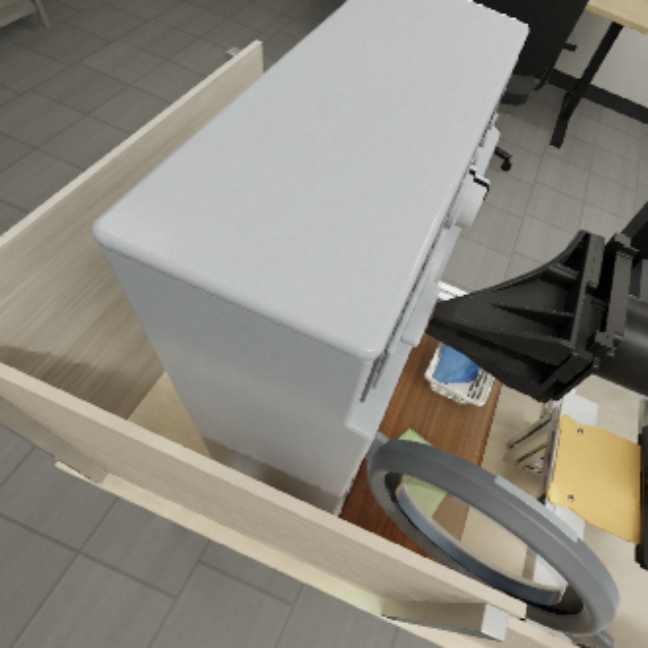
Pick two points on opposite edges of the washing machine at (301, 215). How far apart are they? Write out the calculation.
Actual span ≈ 14.3 cm
Edges: (165, 159), (423, 266)
Span in the image = √((423 - 165)² + (266 - 159)²) = 279 px
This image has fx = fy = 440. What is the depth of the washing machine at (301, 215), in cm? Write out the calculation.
Depth = focal length × actual span / span in the image = 440 × 14.3 / 279 = 22.6 cm
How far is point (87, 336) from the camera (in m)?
0.557
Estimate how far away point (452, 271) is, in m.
2.042
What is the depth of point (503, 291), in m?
0.278
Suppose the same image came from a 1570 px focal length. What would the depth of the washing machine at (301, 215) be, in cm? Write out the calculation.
Depth = focal length × actual span / span in the image = 1570 × 14.3 / 279 = 80.5 cm
